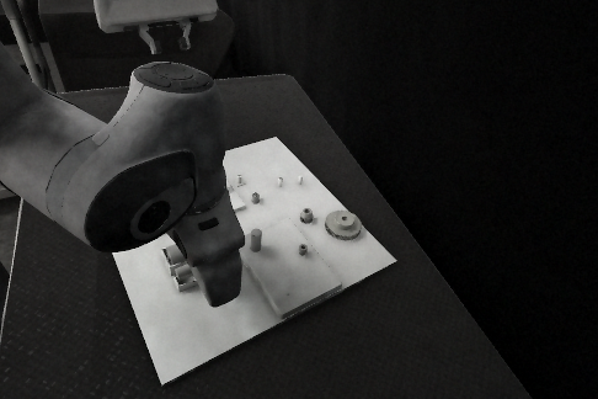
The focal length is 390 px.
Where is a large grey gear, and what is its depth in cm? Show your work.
Position in the image: (337, 225)
Edge pixels: (326, 219), (360, 231)
Size in the image = √((360 − 326)² + (231 − 219)²) = 36 px
Real size ≈ 6.0 cm
Depth = focal length × real size / size in the image = 390 × 6.0 / 36 = 65.0 cm
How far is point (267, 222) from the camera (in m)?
0.674
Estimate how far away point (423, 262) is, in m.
0.643
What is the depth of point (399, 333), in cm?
55.0
